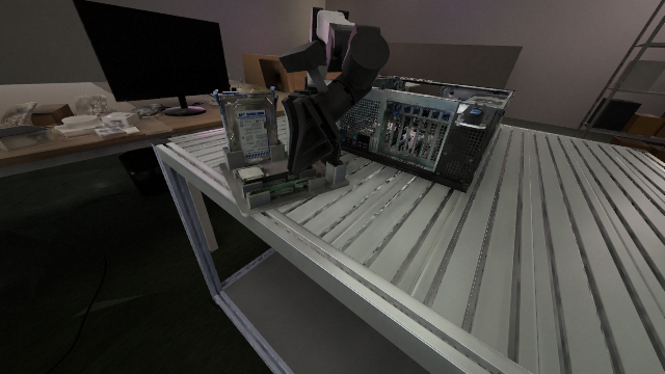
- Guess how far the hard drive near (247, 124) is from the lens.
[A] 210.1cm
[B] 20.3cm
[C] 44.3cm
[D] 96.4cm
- C
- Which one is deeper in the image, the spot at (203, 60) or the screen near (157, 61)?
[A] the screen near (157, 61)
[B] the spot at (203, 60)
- B
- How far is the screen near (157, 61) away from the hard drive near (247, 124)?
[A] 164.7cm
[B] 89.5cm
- B
